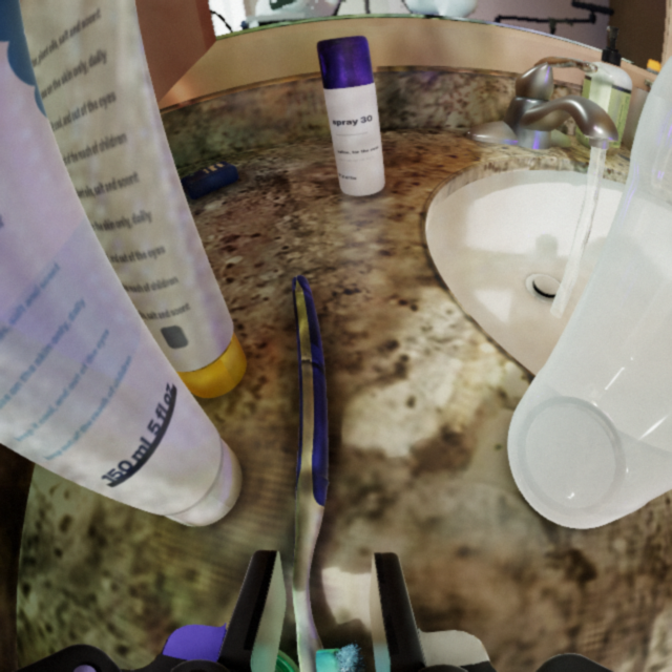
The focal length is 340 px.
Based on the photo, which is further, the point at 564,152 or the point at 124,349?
the point at 564,152

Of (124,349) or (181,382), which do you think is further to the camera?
(181,382)

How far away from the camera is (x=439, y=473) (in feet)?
0.361

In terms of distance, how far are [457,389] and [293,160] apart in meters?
0.287

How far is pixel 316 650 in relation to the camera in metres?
0.069

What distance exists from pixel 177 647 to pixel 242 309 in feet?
0.504

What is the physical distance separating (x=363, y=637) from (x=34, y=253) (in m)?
0.125

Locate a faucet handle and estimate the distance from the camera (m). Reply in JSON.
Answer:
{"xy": [543, 78], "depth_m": 0.248}

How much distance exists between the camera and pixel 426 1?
25.0 centimetres

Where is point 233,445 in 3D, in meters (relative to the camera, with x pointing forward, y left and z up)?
(0.125, 0.040, -0.042)

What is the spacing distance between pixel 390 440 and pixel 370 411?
0.047 feet

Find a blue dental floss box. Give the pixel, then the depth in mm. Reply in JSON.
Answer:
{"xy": [209, 183], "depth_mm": 277}

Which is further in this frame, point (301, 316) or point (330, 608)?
point (301, 316)

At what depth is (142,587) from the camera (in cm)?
8.7

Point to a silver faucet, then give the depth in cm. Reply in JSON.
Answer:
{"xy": [524, 112], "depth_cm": 29.0}

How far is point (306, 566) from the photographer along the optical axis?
0.087 metres

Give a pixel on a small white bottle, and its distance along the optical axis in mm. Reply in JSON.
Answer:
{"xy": [356, 116], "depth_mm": 195}

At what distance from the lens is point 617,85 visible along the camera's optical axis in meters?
0.237

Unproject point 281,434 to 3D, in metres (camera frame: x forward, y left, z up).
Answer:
(0.127, 0.021, -0.037)

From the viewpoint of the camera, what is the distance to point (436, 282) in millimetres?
173

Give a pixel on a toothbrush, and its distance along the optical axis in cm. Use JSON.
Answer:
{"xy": [312, 399], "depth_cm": 12.2}

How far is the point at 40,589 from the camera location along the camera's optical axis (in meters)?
0.079
